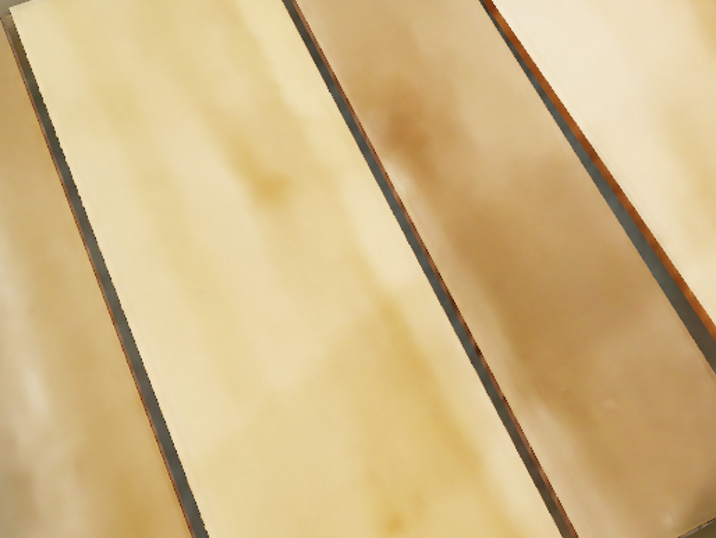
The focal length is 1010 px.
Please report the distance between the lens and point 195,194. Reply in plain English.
The camera is 27.6 centimetres from point 195,194.
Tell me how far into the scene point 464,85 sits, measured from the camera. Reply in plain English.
28.5 centimetres from the camera.
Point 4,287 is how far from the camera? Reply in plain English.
About 26.8 centimetres.
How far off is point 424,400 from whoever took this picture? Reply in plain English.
The camera is 24.2 centimetres from point 424,400.
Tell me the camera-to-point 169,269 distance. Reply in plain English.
26.6 centimetres from the camera.
